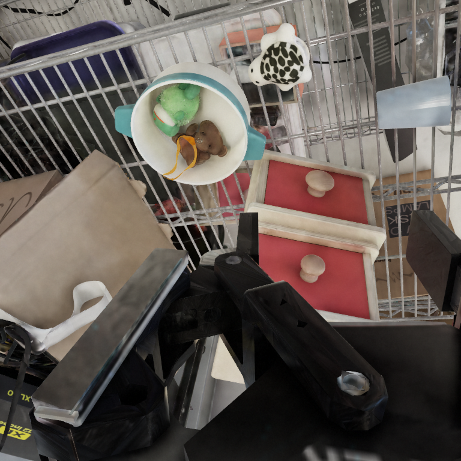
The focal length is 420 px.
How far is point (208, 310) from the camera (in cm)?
12.6
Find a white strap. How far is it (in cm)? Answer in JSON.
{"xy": [39, 340], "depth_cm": 45.9}
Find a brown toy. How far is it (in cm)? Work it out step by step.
Pixel: (213, 141)
Edges: (180, 132), (196, 165)
Span in pixels = √((196 - 180)² + (165 - 132)²) = 37 px
Actual span ≈ 4.1 cm
Distance from the camera = focal length × actual span / span in pixels = 420 × 4.1 / 37 = 46.5 cm
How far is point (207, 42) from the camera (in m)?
0.435
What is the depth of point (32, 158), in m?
0.732
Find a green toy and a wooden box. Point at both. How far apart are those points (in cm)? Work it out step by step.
Green toy: at (179, 98), depth ≈ 45.4 cm
Wooden box: at (322, 207), depth ≈ 46.3 cm
Offset in the image plane ≈ 19.5 cm
Depth offset = 46.3 - 45.4 = 0.9 cm
Distance = √(offset in the image plane² + depth offset²) = √(19.5² + 0.9²) = 19.5 cm
